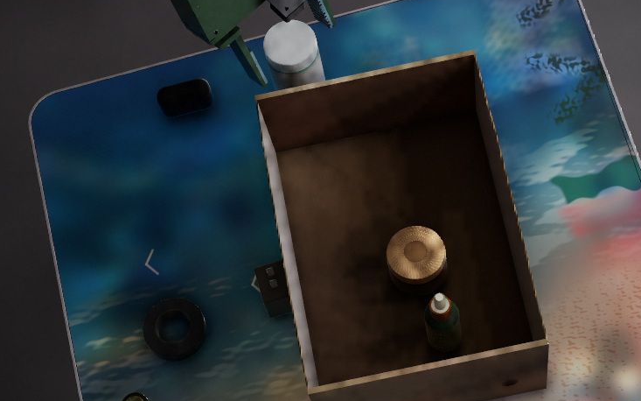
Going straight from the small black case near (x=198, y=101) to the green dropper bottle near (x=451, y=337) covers 0.4 metres.
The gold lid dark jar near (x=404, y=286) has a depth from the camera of 1.6 metres.
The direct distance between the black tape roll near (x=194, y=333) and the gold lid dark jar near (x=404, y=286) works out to 0.2 metres.
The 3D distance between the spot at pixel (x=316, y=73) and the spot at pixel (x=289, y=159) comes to 0.1 metres.
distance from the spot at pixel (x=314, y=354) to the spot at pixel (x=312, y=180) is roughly 0.2 metres
